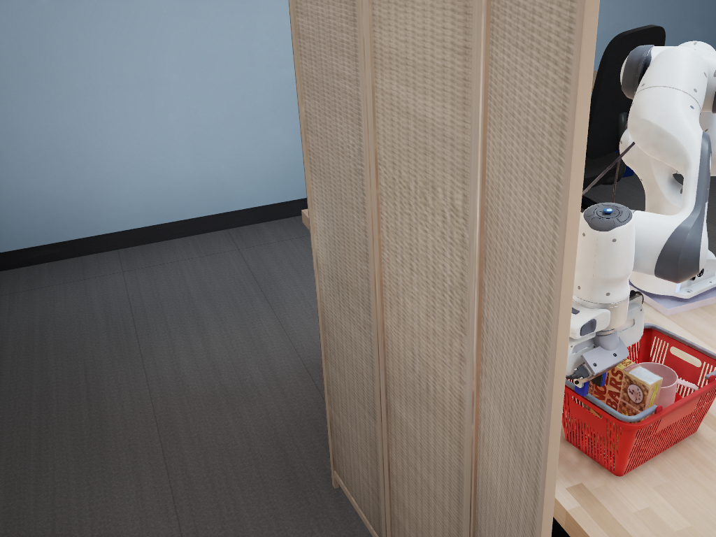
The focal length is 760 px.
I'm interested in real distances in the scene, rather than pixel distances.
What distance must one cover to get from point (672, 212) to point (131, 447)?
1906 millimetres

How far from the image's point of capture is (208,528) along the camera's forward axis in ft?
7.472

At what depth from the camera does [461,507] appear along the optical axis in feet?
5.114

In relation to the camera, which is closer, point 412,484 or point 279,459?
point 412,484

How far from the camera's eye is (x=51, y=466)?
256.0 centimetres

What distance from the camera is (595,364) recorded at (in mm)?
1155

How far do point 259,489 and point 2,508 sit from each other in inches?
31.91

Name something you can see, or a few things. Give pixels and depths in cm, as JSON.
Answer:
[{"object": "red basket", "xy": [676, 363], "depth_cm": 141.2}]

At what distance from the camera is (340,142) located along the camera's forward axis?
170.8 centimetres

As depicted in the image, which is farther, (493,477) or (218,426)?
(218,426)

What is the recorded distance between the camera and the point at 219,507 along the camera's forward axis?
7.712 ft

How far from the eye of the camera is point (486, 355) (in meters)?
1.271

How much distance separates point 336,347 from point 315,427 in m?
0.702

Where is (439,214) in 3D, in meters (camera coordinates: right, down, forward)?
(0.145, -0.097, 1.354)

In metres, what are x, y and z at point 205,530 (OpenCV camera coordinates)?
(-0.457, 0.783, 2.271)

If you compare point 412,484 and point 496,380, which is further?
point 412,484

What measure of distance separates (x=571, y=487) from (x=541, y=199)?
23.83 inches

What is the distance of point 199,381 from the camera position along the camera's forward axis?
2966mm
